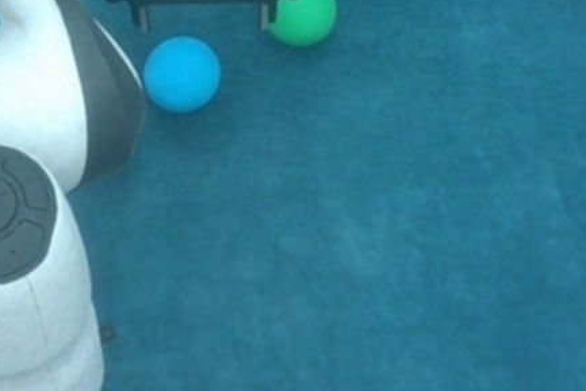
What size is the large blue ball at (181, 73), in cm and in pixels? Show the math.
Real size ≈ 6.2 cm
Edge pixels: (155, 101), (208, 47)
Size in pixels = √((208 - 155)² + (101 - 47)²) = 76 px
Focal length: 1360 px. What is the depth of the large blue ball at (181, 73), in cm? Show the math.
Depth = focal length × real size / size in pixels = 1360 × 6.2 / 76 = 110.9 cm
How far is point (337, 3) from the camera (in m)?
1.221
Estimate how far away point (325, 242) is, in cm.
105.7
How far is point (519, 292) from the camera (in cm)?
103.1
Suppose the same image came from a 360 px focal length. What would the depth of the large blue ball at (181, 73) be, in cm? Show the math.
Depth = focal length × real size / size in pixels = 360 × 6.2 / 76 = 29.4 cm
